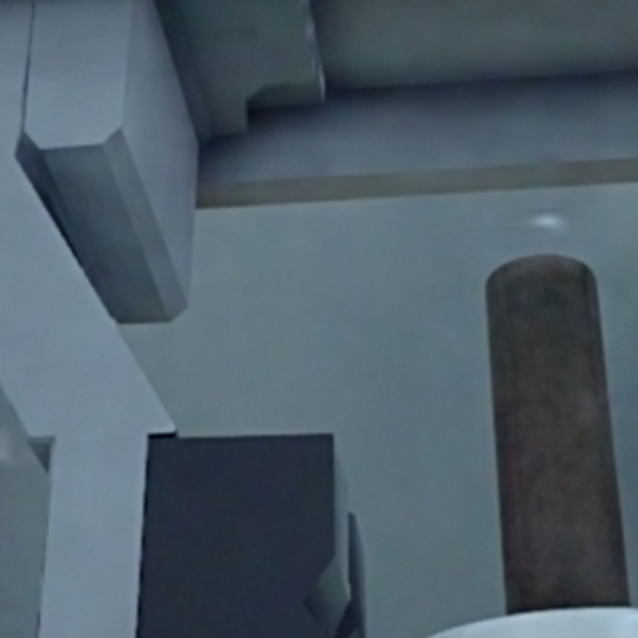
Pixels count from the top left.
The spot at pixel (186,288) or the spot at pixel (393,359), which one's closer? Answer: spot at pixel (186,288)
What's the depth of the spot at pixel (143,606) in this frame? I need it in centimetres. Just the number. Answer: 7.9
Give the 3D distance separating the spot at pixel (61,39) and the spot at pixel (115,71). I need it in centimetres. Just the number. Answer: 0.4
How far is the spot at pixel (538,604) from me, looking through this camera? I need it in centimetres. Just the number. Answer: 8.7
Please tell me the depth of the spot at pixel (115,71) as seen from the camera. I need it in centimetres. Just the number. Answer: 9.3
Less than 4cm from the camera: is that where the spot at pixel (61,39) is? Answer: no
